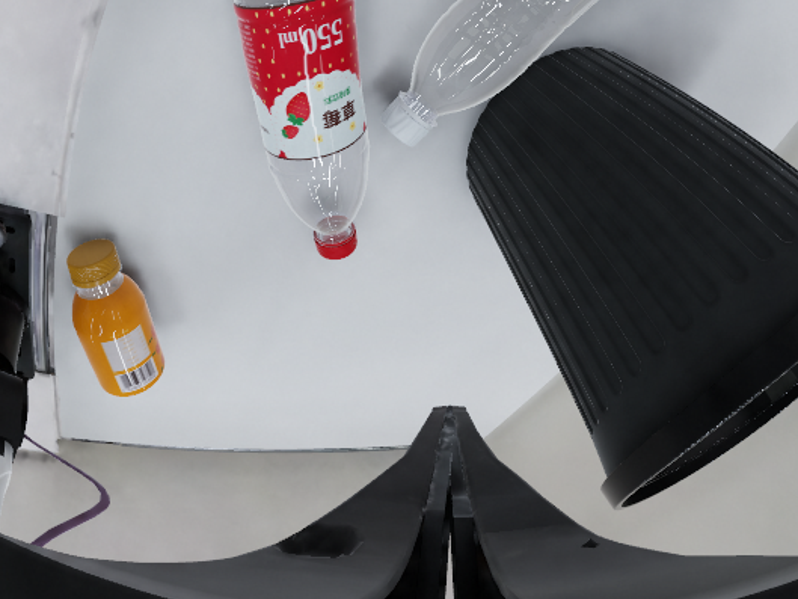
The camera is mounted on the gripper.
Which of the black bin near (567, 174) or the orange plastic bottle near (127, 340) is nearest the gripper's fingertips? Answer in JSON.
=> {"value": "black bin"}
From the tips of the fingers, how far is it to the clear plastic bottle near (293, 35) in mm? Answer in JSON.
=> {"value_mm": 181}
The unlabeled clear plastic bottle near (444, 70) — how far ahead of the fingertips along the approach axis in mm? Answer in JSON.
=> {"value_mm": 204}
